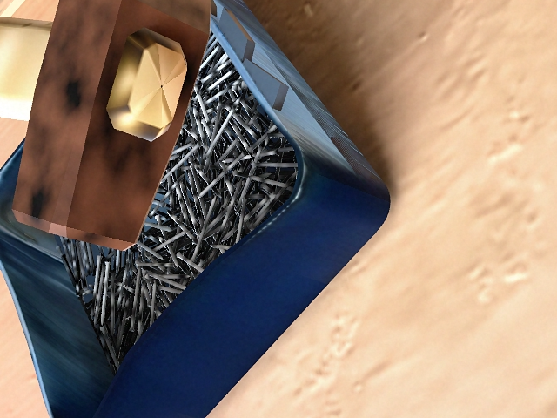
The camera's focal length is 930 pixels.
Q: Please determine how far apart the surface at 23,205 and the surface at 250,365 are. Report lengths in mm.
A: About 90 mm, straight-line.
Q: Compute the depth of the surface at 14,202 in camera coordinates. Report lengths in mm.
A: Looks like 182 mm.
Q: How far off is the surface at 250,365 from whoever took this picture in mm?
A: Roughly 247 mm.
